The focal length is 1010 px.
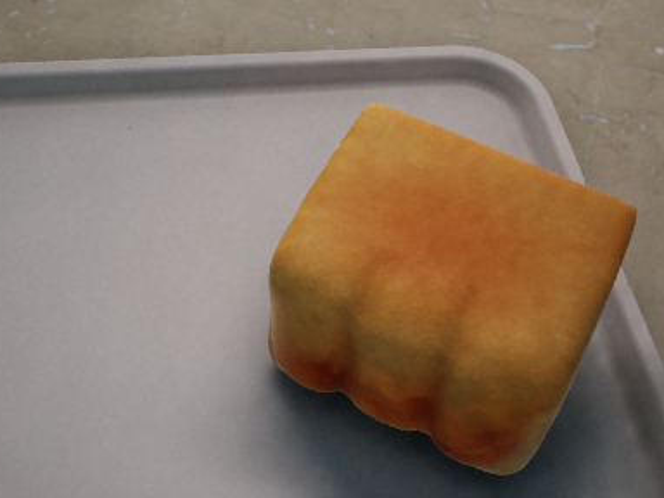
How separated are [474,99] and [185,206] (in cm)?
12.1

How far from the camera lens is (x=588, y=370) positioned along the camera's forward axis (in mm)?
313

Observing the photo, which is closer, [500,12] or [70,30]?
[70,30]

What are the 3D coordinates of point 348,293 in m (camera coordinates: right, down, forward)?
(0.004, 0.011, 0.260)

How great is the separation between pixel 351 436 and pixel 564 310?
7.5 cm

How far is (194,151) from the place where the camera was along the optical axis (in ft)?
1.157

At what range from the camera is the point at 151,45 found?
0.388m

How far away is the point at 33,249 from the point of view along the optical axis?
320mm

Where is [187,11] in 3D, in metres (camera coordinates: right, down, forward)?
(-0.058, -0.095, 0.403)

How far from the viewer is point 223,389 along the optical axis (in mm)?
296

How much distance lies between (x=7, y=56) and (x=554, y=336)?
237 mm

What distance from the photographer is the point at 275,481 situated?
28.0cm

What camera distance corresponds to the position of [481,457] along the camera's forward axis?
26.9cm

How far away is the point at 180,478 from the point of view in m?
0.278

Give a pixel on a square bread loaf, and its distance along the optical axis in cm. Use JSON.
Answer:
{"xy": [450, 317], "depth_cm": 25.5}

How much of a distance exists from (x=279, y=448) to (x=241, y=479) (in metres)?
0.014

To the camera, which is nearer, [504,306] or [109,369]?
[504,306]

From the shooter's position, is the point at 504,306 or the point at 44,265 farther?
the point at 44,265
